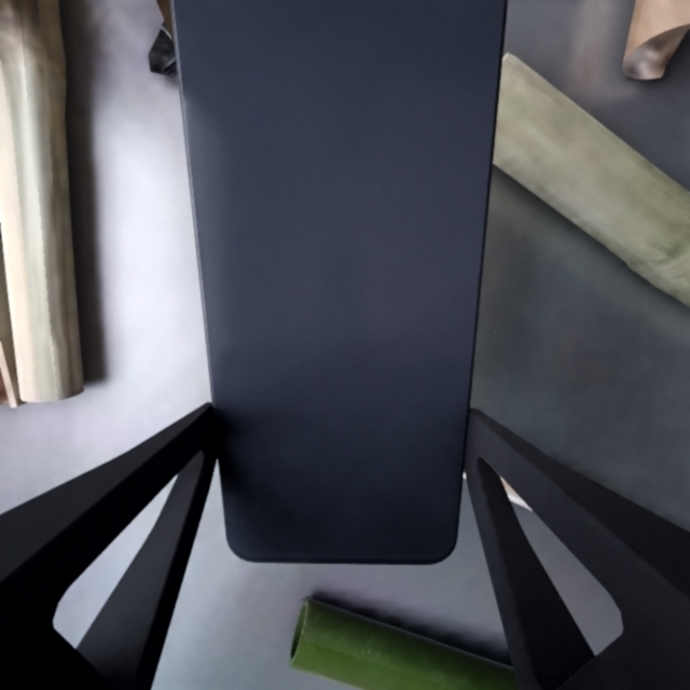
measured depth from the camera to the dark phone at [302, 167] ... 86 mm
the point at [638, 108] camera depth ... 203 mm
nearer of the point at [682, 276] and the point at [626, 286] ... The point at [682, 276]
